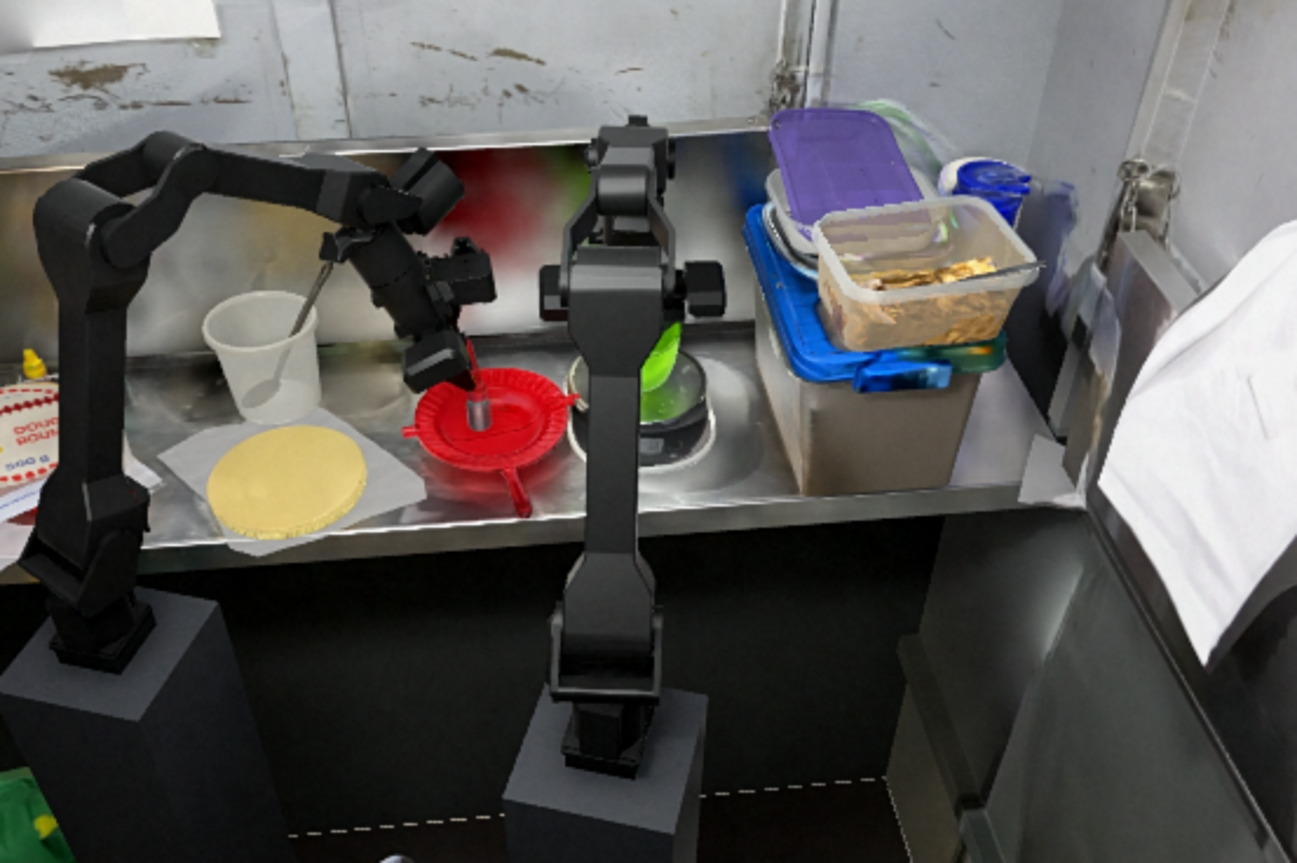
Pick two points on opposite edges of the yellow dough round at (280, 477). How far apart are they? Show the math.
Physical size ≈ 15.2 cm
Edge pixels: (209, 477), (360, 477)
Apparent size = 360 - 209 = 151 px
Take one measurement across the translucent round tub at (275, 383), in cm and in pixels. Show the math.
Physical size ≈ 14.6 cm
Edge pixels: (259, 291), (263, 424)
Apparent size = sqrt((263 - 259)^2 + (424 - 291)^2) = 133 px
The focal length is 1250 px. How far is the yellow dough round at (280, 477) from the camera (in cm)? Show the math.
Depth = focal length * physical size / apparent size = 1250 * 15.2 / 151 = 125.8 cm
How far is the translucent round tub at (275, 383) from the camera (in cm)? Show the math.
Depth = focal length * physical size / apparent size = 1250 * 14.6 / 133 = 137.2 cm
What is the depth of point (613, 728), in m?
0.967
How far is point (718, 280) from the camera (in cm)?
124.6
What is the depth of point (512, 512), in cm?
124.7
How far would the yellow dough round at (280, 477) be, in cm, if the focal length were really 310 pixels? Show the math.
Depth = focal length * physical size / apparent size = 310 * 15.2 / 151 = 31.2 cm
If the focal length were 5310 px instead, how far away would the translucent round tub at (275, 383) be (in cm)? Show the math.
Depth = focal length * physical size / apparent size = 5310 * 14.6 / 133 = 582.9 cm
